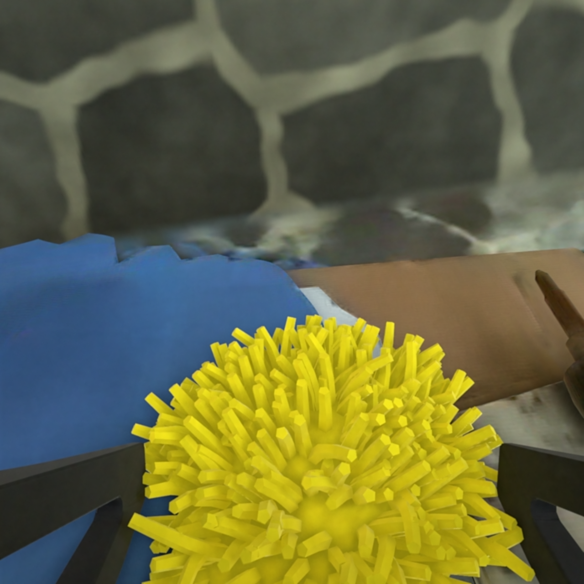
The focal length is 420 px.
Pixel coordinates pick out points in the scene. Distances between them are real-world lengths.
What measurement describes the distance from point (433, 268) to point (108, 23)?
0.231 metres

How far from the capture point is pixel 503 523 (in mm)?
96

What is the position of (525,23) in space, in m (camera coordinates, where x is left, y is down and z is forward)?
(-0.150, -0.171, 0.268)

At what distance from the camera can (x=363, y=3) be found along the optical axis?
25.1cm

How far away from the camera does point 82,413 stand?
0.142 m

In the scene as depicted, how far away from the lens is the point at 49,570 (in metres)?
0.107

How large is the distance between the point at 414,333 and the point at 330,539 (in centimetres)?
10.2

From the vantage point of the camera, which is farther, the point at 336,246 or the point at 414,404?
the point at 336,246

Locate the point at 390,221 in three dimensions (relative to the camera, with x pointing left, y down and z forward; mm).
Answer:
(-84, -60, 355)

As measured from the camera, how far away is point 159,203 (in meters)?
0.321

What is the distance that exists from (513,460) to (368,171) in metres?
0.261

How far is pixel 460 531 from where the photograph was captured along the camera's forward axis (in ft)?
0.303

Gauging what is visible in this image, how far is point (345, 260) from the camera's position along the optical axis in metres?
0.377

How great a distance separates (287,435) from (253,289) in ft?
0.349

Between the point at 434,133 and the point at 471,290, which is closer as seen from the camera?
the point at 471,290

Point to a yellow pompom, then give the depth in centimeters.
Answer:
(339, 441), 10.7 centimeters

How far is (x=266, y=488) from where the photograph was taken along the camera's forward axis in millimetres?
87

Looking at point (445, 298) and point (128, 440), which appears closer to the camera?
point (128, 440)
